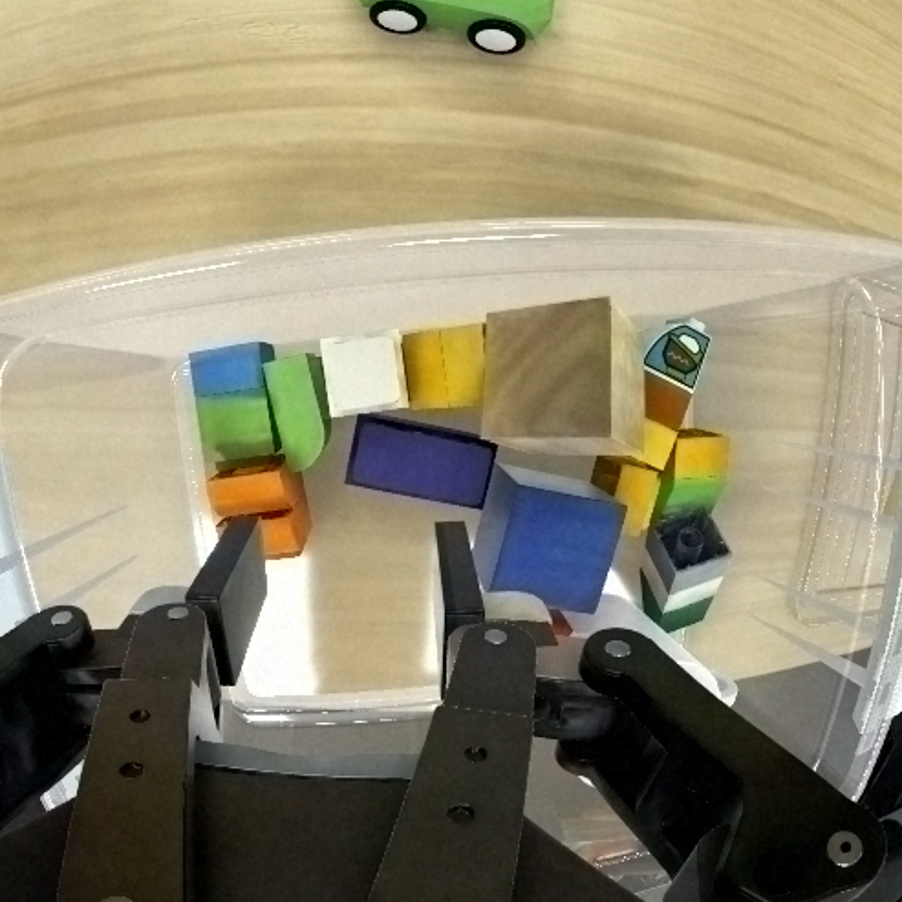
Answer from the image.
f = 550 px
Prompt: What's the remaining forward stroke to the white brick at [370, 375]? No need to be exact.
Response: about 9 cm

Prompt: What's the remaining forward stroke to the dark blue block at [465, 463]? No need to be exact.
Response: about 11 cm

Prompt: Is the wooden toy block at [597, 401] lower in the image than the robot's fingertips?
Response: no

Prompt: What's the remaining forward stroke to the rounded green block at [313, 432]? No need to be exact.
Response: about 10 cm

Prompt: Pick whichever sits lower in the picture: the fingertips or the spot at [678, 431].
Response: the fingertips

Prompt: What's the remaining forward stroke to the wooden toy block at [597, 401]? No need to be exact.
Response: about 5 cm

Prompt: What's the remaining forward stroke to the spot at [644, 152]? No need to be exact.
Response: about 16 cm

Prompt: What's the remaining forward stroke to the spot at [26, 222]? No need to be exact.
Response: about 15 cm

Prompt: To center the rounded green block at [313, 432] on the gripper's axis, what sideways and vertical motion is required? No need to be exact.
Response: 2 cm to the left, then 0 cm up

